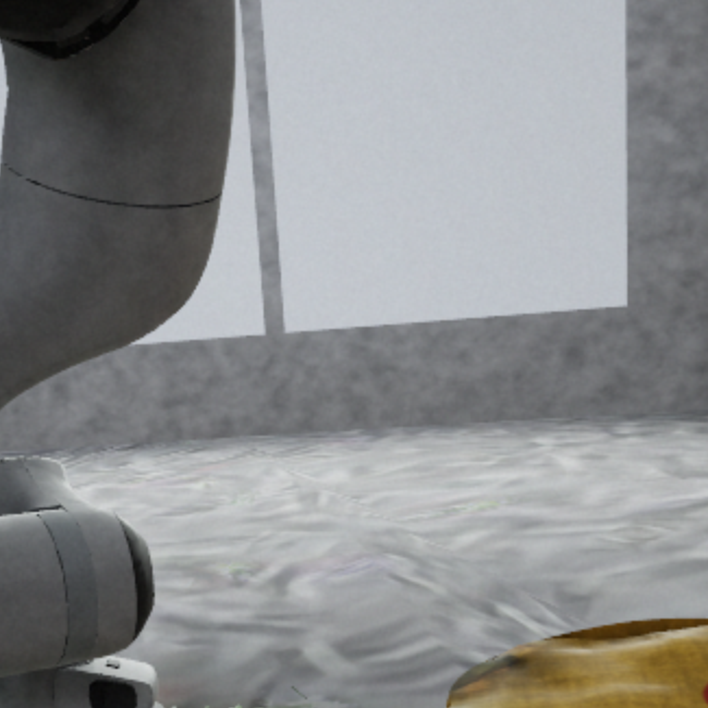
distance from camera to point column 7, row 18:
413 millimetres
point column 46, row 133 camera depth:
500 millimetres
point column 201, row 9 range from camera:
499 millimetres
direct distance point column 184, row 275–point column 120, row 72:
102 millimetres
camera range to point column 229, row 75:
528 millimetres
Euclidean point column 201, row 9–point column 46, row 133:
85 millimetres
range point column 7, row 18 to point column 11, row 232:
130 millimetres
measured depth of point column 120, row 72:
487 millimetres
